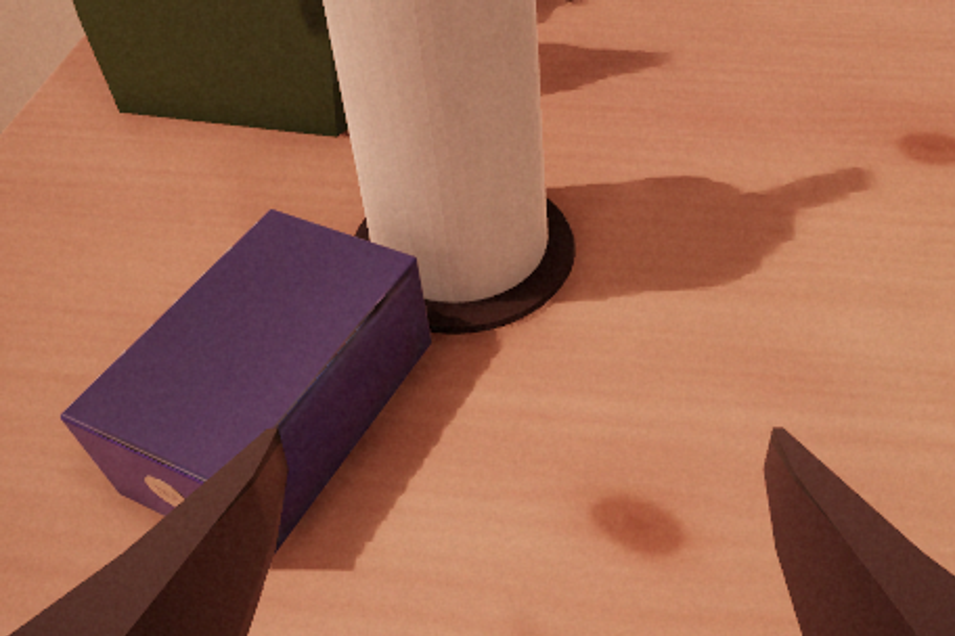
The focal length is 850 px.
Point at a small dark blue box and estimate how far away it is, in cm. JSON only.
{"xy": [298, 335], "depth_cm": 26.8}
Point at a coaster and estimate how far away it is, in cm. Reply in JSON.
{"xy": [562, 237], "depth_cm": 35.3}
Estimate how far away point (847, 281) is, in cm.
33.9
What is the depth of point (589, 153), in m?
0.394
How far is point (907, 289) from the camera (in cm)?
33.6
